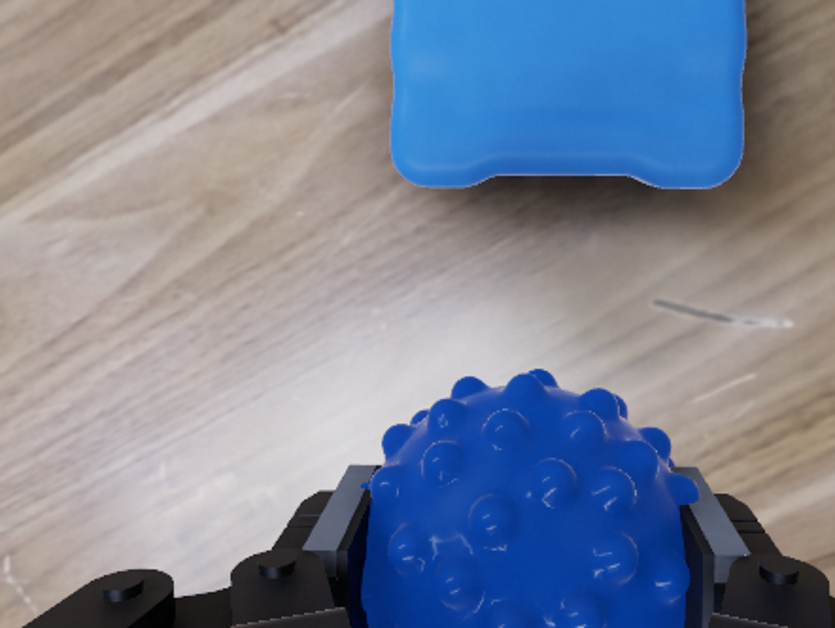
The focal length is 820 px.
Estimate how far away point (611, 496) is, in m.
0.118
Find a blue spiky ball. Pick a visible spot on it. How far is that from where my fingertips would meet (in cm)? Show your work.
Where the fingertips would meet: pixel (521, 525), depth ≈ 14.9 cm
Blue spiky ball: pixel (535, 505), depth ≈ 11.8 cm
Ahead = object depth − fingertip depth = 11.8 − 14.9 = -3.1 cm
Right of the fingertips ≈ 0.0 cm
Down from the fingertips ≈ -1.3 cm
Distance = √(ahead² + right² + down²) = √((-3.1)² + 0.0² + (-1.3)²) = 3.4 cm
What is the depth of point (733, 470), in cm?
23.1
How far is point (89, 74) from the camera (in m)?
0.232
